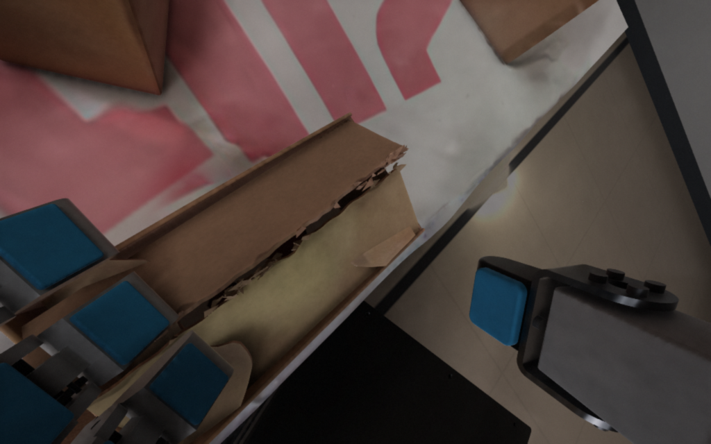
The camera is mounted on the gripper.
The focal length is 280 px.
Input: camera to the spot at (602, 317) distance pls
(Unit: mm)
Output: approximately 69 millimeters
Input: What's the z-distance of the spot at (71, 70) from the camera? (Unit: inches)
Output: approximately 9.5 inches
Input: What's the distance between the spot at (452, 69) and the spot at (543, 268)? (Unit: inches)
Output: approximately 46.4 inches
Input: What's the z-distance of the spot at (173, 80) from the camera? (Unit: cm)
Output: approximately 28.7 centimeters
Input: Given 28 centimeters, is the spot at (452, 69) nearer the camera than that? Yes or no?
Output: no
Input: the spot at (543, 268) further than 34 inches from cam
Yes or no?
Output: yes
